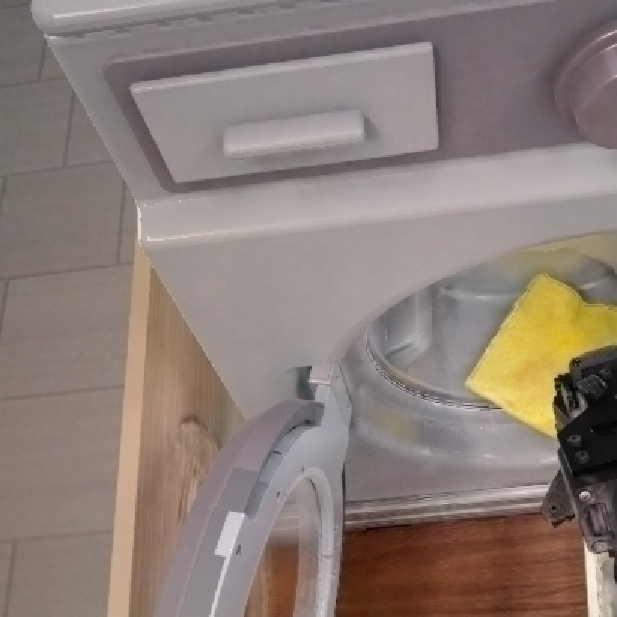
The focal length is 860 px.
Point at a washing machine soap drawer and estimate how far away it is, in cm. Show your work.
Pixel: (230, 136)
Endpoints: (150, 133), (436, 95)
Span in pixels = √((436 - 150)² + (133 - 95)²) = 289 px
Actual span ≈ 10.0 cm
Depth = focal length · actual span / span in pixels = 860 · 10.0 / 289 = 29.8 cm
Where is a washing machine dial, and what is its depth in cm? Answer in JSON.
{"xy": [605, 88], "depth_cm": 27.2}
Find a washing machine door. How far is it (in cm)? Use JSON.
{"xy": [270, 474], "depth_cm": 36.6}
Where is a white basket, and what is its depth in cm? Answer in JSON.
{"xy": [610, 596], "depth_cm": 61.6}
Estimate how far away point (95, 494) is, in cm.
165.8
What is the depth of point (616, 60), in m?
0.270
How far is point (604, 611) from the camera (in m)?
0.614
